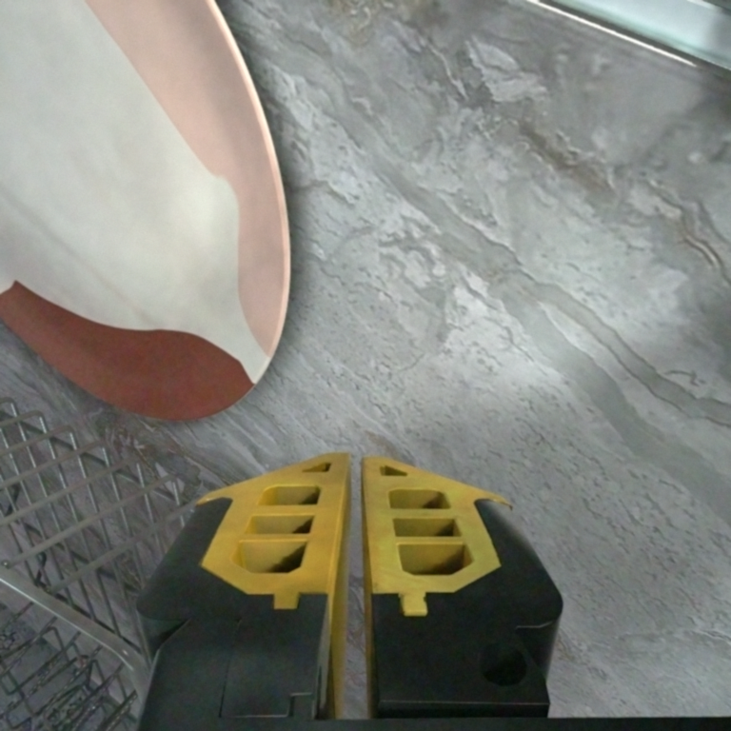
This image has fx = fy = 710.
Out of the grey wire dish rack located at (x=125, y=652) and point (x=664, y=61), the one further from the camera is the grey wire dish rack located at (x=125, y=652).
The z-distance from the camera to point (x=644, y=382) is 20.8 centimetres.
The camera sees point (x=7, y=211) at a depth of 34.0 centimetres.
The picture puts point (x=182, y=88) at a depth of 24.2 centimetres.
